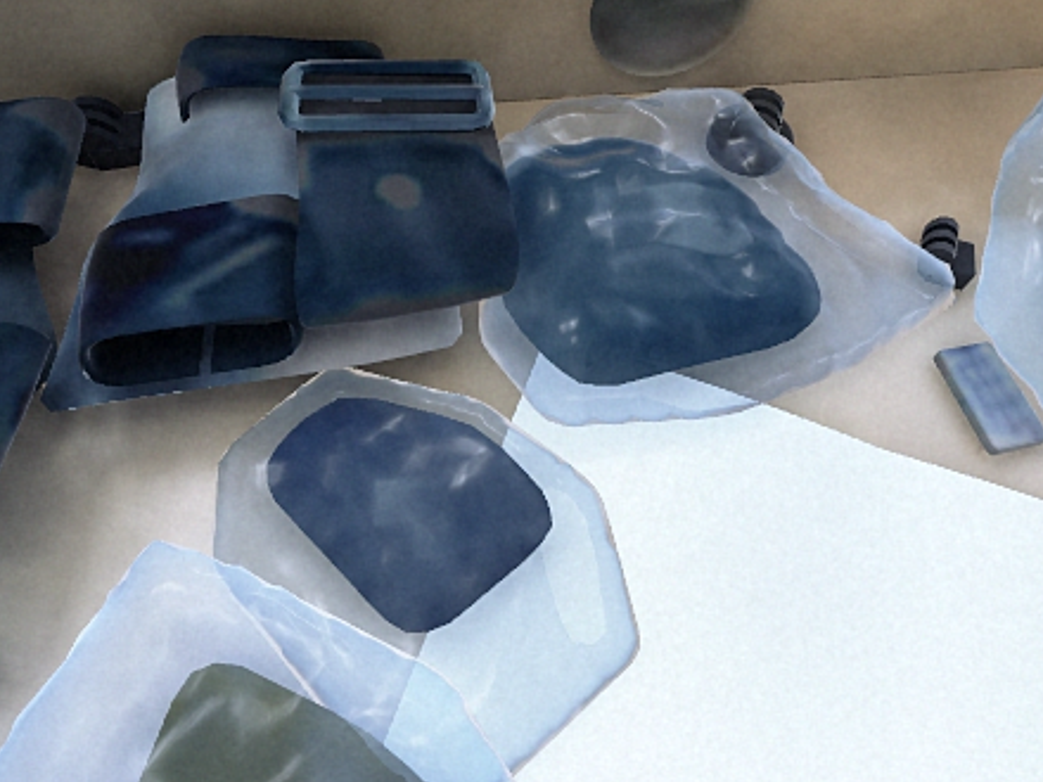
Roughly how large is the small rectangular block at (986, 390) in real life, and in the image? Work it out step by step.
Real span ≈ 3.4 cm
Opposite edges: (960, 345), (1021, 449)
Span in pixels = √((1021 - 960)² + (449 - 345)²) = 121 px
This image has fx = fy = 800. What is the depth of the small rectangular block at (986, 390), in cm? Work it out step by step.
Distance = focal length · real span / span in pixels = 800 · 3.4 / 121 = 22.5 cm
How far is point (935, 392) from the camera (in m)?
0.235
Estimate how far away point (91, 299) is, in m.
0.160
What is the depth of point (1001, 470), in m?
0.224
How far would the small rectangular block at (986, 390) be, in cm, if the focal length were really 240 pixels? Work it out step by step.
Distance = focal length · real span / span in pixels = 240 · 3.4 / 121 = 6.7 cm
